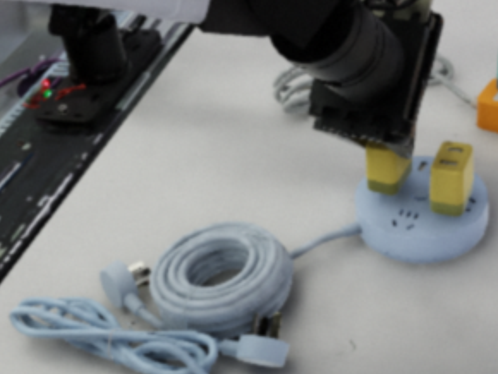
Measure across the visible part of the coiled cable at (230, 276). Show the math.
Physical size ~ 12.9 cm
Edges: (135, 314), (289, 253)
Size in the image = sqrt((289 - 135)**2 + (314 - 253)**2) = 166 px
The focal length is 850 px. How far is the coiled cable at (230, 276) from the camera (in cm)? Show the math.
Depth = focal length * physical size / size in the image = 850 * 12.9 / 166 = 66.1 cm
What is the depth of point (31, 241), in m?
0.773
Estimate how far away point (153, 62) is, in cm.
100.4
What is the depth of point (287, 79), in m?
0.868
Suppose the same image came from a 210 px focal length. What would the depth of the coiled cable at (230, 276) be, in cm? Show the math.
Depth = focal length * physical size / size in the image = 210 * 12.9 / 166 = 16.3 cm
